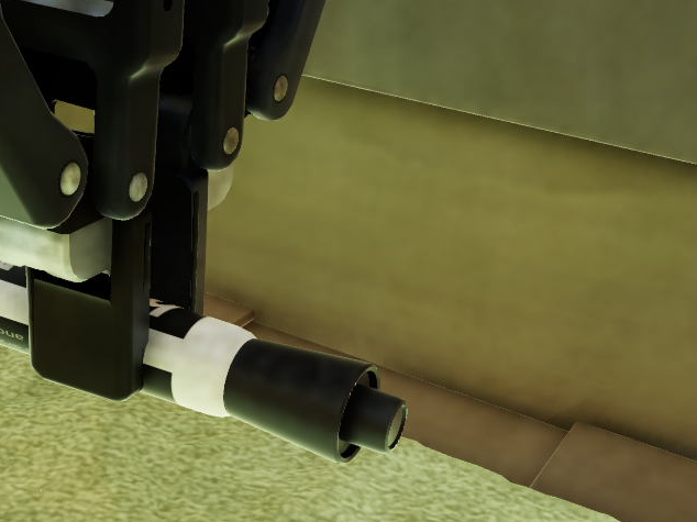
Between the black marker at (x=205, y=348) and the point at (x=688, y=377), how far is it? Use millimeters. around 138 mm
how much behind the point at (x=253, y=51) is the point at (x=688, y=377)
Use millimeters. around 62 mm
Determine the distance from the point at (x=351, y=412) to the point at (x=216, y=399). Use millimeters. around 25 mm
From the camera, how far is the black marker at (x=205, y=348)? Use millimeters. around 198 mm
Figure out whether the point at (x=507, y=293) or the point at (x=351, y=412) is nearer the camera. the point at (x=351, y=412)
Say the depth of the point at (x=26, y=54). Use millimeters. around 183 mm
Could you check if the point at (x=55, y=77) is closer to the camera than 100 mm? no
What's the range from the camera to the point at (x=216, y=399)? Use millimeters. around 198 mm
